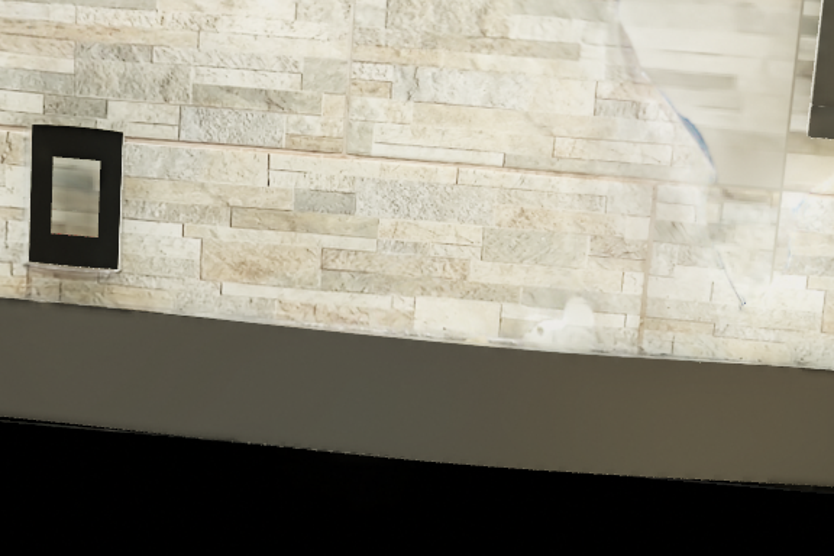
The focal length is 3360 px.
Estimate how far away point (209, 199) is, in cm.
301.1
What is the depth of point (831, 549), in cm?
307.7
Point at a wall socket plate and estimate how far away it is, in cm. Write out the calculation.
Position in the image: (57, 142)
Opposite edges: (73, 266), (78, 126)
Size in the image = √((78 - 73)² + (266 - 126)²) = 140 px
Physical size ≈ 13.2 cm
Depth = focal length · physical size / size in the image = 3360 · 13.2 / 140 = 316.8 cm
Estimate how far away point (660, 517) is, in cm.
308.2
